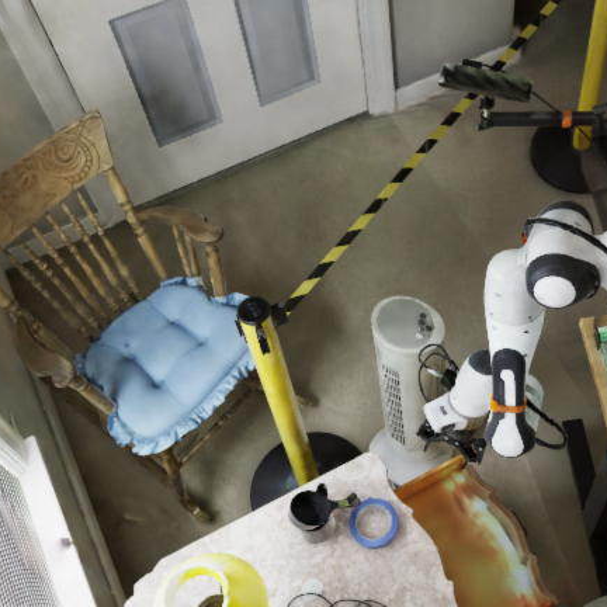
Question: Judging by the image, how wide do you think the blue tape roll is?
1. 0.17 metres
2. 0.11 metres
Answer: 2.

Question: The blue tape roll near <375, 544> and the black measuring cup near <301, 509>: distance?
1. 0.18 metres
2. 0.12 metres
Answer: 1.

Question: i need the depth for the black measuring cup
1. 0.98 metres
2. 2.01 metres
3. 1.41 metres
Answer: 2.

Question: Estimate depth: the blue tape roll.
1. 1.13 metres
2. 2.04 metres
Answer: 2.

